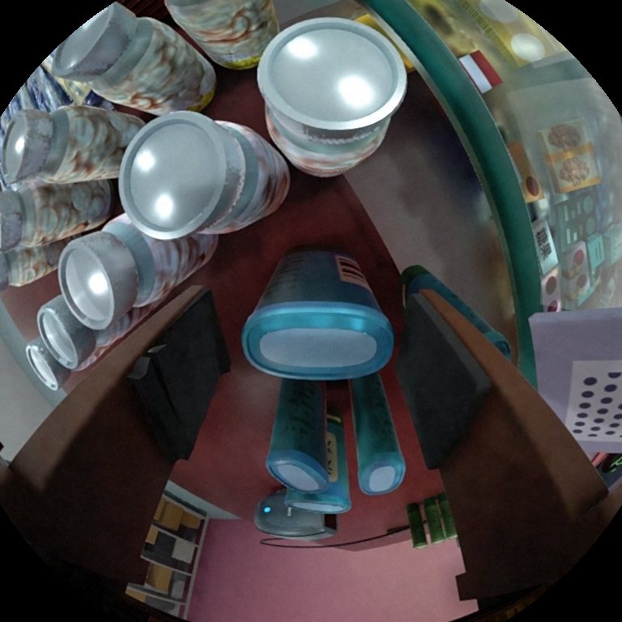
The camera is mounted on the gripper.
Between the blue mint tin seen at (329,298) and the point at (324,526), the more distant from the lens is the point at (324,526).
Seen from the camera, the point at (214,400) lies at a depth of 18.4 cm.
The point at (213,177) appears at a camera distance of 4.3 cm.
